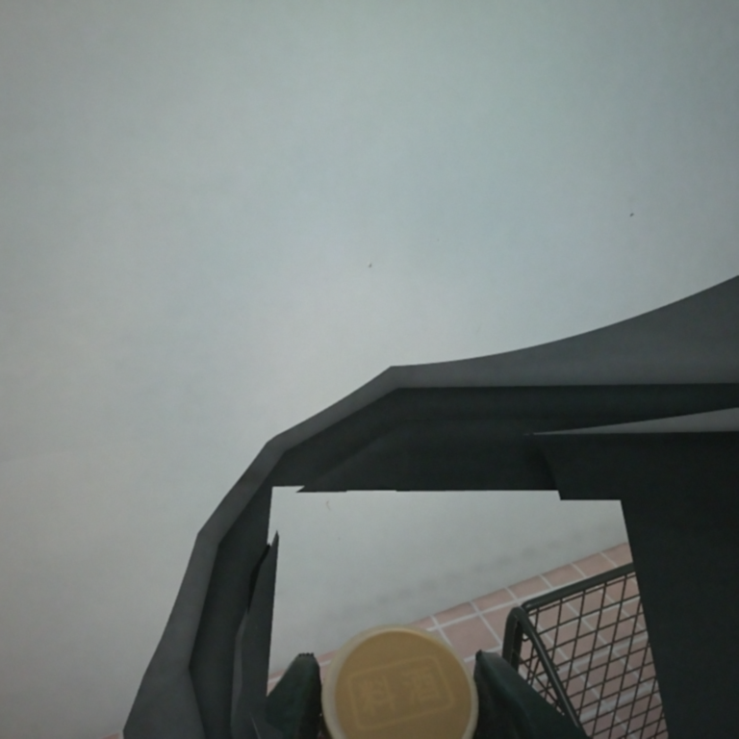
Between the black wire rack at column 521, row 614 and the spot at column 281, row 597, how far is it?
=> 27.0 centimetres
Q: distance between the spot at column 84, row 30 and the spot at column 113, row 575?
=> 33.9 centimetres
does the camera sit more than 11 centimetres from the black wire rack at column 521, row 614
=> Yes
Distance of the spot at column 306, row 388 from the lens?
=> 35.4 centimetres
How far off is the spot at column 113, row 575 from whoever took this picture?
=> 33.6 centimetres
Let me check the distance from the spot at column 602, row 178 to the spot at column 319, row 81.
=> 26.1 centimetres
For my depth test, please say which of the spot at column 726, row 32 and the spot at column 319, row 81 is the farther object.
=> The spot at column 726, row 32
